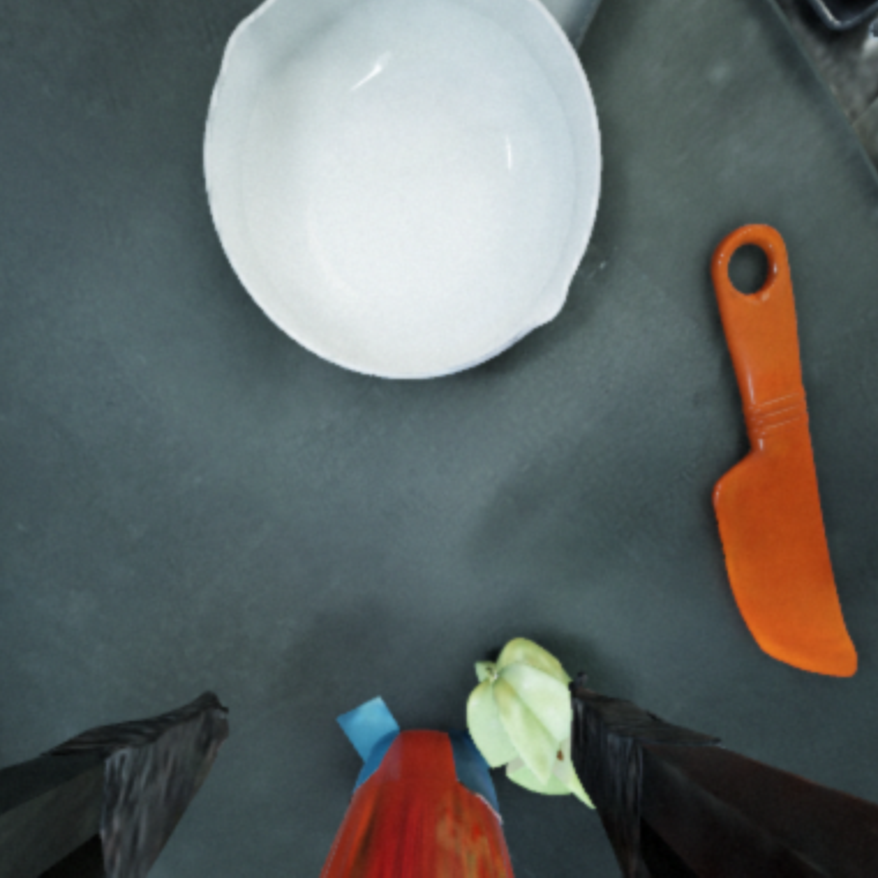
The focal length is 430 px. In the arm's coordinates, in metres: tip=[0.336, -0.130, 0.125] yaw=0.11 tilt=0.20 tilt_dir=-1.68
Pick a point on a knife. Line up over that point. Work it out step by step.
Knife: at (782, 613)
Where the gripper would land: (426, 512)
Error right in the picture ≈ 0.155 m
Error up in the picture ≈ -0.043 m
Picture right, in the arm's axes = (cos(yaw), sin(yaw)) = (cos(0.11), sin(0.11)) = (0.994, 0.110)
Picture up, in the arm's axes = (-sin(yaw), cos(yaw)) = (-0.110, 0.994)
Move = error right * picture right + error up * picture up = 0.155 * (0.994, 0.110) + (-0.043) * (-0.110, 0.994) = (0.159, -0.026) m
Target = tip + move = (0.336, -0.130) + (0.159, -0.026) = (0.495, -0.156) m
Length of the move = sqrt(0.159^2 + (-0.026)^2) = 0.161 m
Lined up to begin with (within 0.02 m)? 0.161 >= 0.02, so no
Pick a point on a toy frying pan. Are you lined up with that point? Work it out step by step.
Toy frying pan: at (447, 241)
Where the gripper would land: (426, 512)
Error right in the picture ≈ 0.009 m
Error up in the picture ≈ 0.110 m
Picture right, in the arm's axes = (cos(yaw), sin(yaw)) = (cos(0.11), sin(0.11)) = (0.994, 0.110)
Picture up, in the arm's axes = (-sin(yaw), cos(yaw)) = (-0.110, 0.994)
Move = error right * picture right + error up * picture up = 0.009 * (0.994, 0.110) + 0.110 * (-0.110, 0.994) = (-0.003, 0.110) m
Target = tip + move = (0.336, -0.130) + (-0.003, 0.110) = (0.333, -0.020) m
Length of the move = sqrt((-0.003)^2 + 0.110^2) = 0.110 m
Lined up (within 0.02 m)? 0.110 >= 0.02, so no
